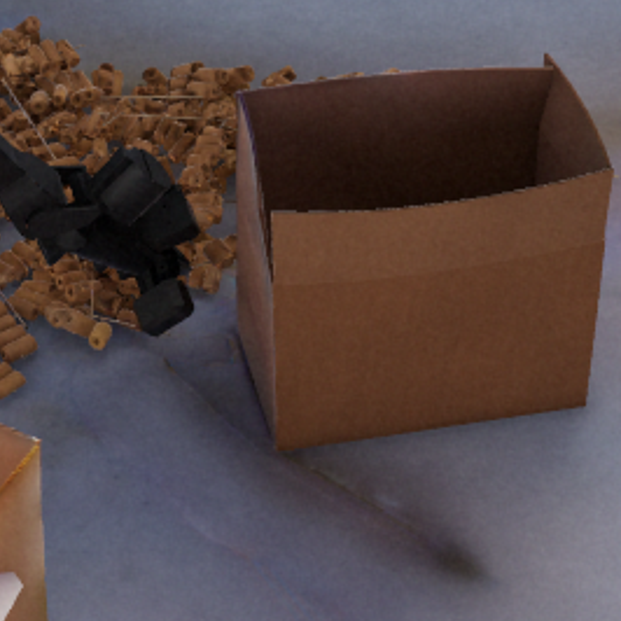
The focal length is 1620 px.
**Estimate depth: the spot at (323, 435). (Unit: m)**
1.75 m

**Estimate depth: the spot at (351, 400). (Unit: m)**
1.73 m

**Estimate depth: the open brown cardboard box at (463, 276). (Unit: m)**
1.63 m

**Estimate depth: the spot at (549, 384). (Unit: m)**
1.79 m

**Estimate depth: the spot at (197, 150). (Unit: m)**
2.02 m

